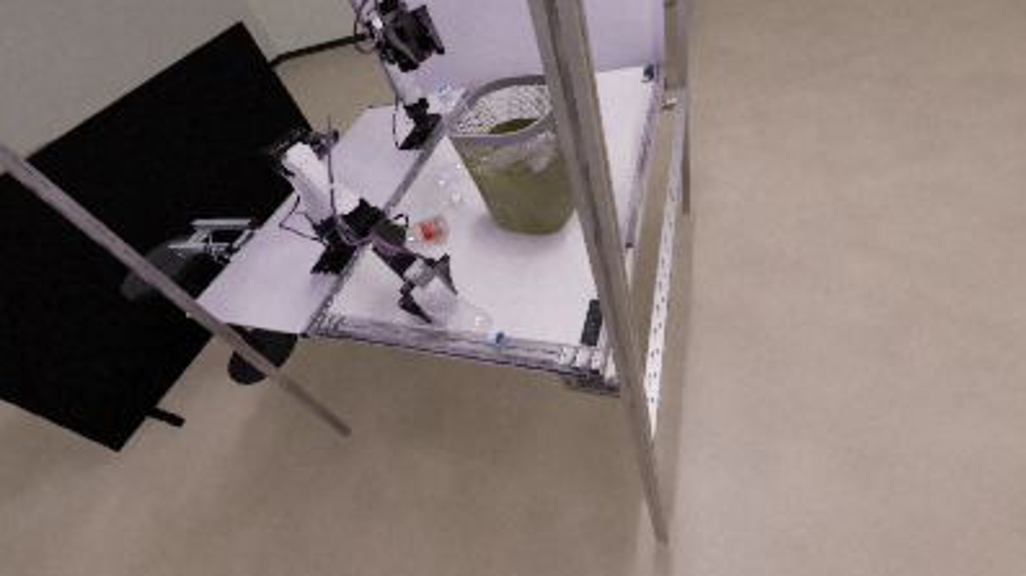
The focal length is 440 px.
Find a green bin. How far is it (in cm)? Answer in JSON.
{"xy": [528, 215], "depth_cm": 104.7}
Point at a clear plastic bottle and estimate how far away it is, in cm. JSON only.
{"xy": [471, 321], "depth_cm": 89.6}
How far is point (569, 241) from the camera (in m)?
1.047
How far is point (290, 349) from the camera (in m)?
2.198
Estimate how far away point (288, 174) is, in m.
1.011
